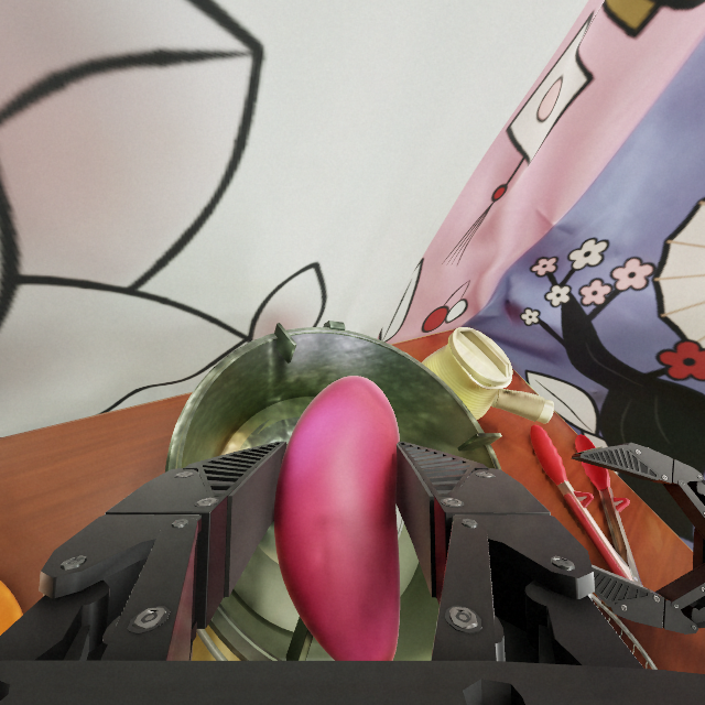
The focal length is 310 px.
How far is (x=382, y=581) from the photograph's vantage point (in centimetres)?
10.2

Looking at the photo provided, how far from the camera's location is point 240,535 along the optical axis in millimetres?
85

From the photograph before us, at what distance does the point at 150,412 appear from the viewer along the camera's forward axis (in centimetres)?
32.7

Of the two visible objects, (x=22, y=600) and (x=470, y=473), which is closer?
(x=470, y=473)

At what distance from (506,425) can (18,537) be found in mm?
591

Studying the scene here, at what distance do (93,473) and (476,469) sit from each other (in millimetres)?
332

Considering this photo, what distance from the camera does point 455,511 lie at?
0.07 meters

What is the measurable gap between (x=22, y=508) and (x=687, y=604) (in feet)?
1.83

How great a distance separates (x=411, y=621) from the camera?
19.0cm

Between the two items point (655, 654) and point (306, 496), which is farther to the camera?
point (655, 654)

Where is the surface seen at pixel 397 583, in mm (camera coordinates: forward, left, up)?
(107, -16, -80)

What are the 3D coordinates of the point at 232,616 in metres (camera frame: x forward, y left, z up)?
(0.136, 0.053, -0.118)

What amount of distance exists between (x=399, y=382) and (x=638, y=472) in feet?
0.83

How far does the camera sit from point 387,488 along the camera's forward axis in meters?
0.12

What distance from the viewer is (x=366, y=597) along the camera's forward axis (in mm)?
98

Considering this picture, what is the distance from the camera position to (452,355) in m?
0.41

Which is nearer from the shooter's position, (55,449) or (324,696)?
(324,696)

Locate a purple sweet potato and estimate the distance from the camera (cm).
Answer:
(313, 544), 10.1 cm
